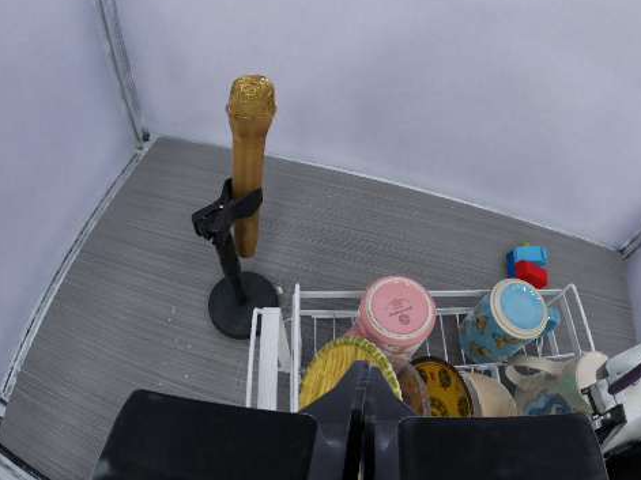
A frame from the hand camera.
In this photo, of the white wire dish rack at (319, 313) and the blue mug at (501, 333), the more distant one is the white wire dish rack.
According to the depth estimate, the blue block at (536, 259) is 58.0 centimetres from the camera.
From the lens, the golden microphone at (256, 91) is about 31.7 centimetres away.
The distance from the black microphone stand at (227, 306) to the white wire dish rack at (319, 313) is 14.1 centimetres.
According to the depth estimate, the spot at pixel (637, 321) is 60.0 centimetres from the camera.
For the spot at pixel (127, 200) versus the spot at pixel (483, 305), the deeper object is the spot at pixel (127, 200).
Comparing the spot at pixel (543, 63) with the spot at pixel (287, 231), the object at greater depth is the spot at pixel (287, 231).
